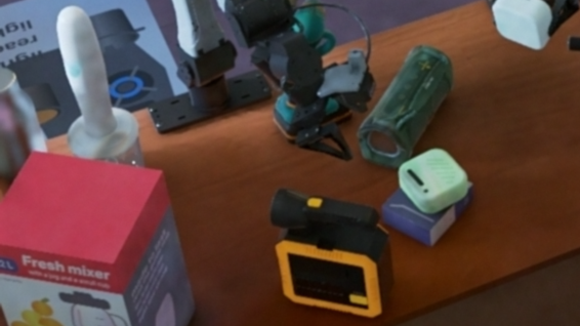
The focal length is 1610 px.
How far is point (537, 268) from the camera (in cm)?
243.8
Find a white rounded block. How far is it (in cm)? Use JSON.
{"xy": [521, 11], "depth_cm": 245.9}
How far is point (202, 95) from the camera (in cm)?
264.0
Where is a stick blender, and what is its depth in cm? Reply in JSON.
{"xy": [98, 116], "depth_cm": 245.4}
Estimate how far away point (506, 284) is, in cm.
244.9
